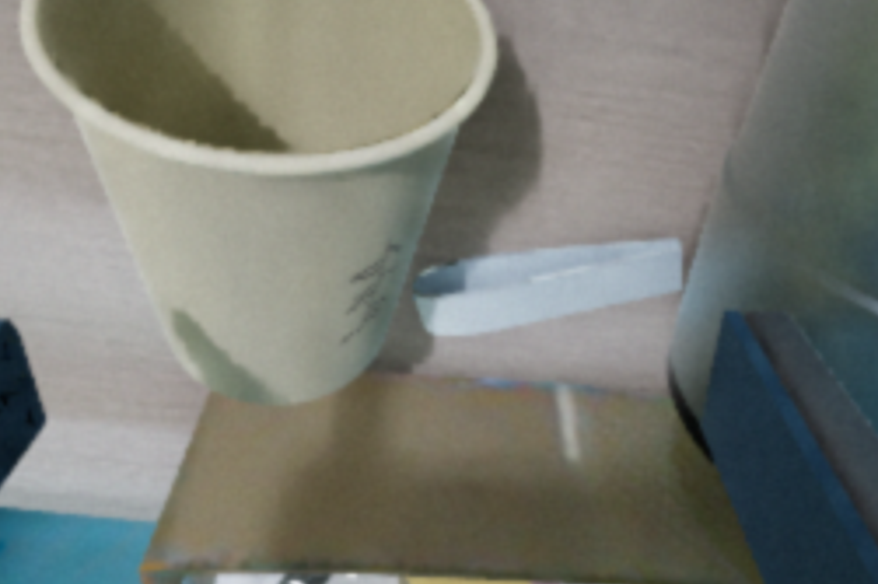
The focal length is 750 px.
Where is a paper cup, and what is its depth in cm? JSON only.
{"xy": [330, 61], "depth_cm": 16.4}
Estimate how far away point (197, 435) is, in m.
0.224
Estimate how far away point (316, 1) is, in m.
0.155
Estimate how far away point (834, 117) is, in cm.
10.8
